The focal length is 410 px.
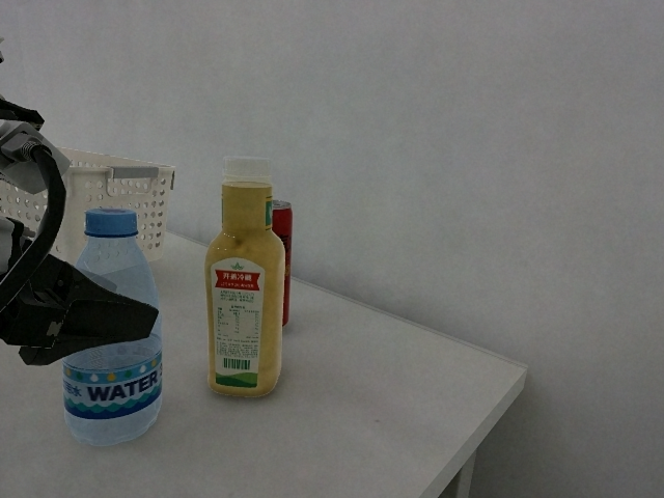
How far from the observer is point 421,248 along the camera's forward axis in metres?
0.500

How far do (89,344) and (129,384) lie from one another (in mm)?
53

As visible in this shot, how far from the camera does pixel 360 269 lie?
56.8 centimetres

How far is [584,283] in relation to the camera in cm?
39.1

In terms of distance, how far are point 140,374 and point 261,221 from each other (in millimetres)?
142

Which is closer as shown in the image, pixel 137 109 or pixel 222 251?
pixel 222 251

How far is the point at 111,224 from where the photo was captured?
0.269 metres

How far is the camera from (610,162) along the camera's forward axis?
1.191ft

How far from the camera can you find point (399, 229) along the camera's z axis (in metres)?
0.516

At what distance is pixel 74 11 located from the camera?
1.050m

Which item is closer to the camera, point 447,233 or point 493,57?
point 493,57

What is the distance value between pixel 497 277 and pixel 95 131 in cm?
107.1

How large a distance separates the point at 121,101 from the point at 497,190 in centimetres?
88.7

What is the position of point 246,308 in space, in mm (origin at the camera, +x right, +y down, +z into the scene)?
(-70, 49, 338)

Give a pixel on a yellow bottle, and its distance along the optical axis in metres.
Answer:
(249, 320), 0.340 metres

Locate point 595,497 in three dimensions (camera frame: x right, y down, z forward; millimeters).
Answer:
(265, 250, 416)

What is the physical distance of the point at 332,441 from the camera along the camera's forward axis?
316 millimetres

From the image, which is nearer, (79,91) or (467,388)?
(467,388)
